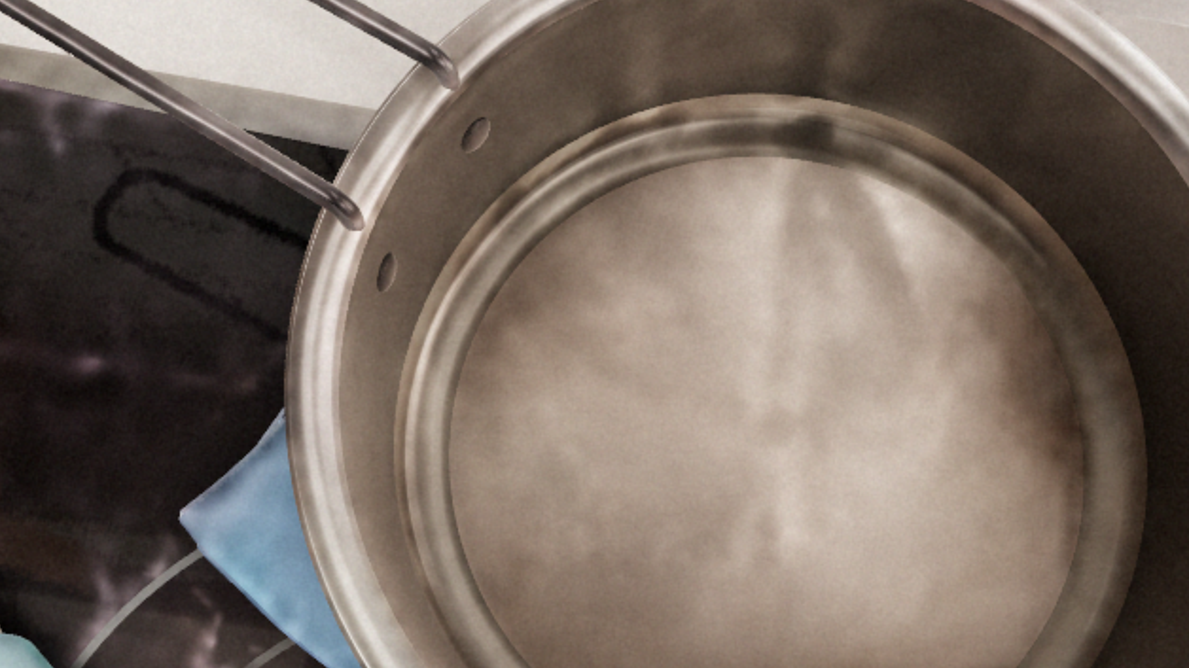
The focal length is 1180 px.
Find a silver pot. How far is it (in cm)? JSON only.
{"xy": [714, 366], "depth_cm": 14.2}
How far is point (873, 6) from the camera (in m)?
0.128
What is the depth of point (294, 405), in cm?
10.6
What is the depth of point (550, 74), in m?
0.126
